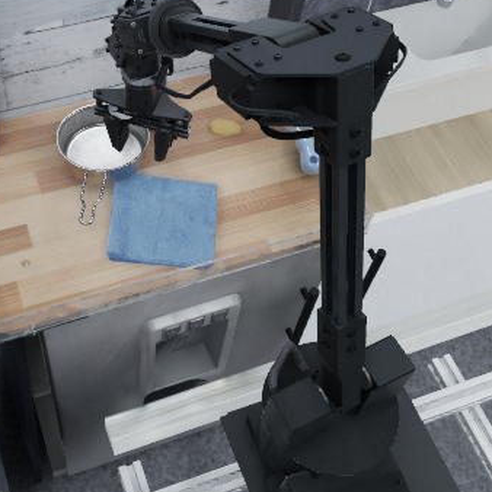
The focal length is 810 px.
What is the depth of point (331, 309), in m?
0.549
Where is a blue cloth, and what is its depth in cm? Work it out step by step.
Location: (143, 223)
Endpoints: (110, 215), (215, 227)
Span in the image = sqrt((215 - 110)^2 + (227 - 215)^2) = 106 px
Real span: about 10.7 cm
Distance from the camera = focal length * real span / span in the image = 810 * 10.7 / 106 = 81.8 cm
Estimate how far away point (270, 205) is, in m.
0.851
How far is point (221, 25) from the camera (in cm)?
57.6
